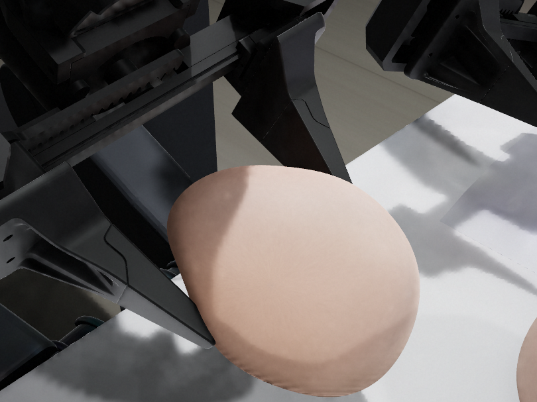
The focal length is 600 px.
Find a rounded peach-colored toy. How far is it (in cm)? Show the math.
Pixel: (328, 263)
Opposite edges: (244, 165), (361, 390)
Apparent span = √((361 - 244)² + (390 - 165)²) = 254 px
True span ≈ 8.6 cm
Depth = focal length · true span / apparent span = 600 · 8.6 / 254 = 20.3 cm
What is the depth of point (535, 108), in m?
0.305
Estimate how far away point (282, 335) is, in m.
0.189
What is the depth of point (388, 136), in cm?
186.5
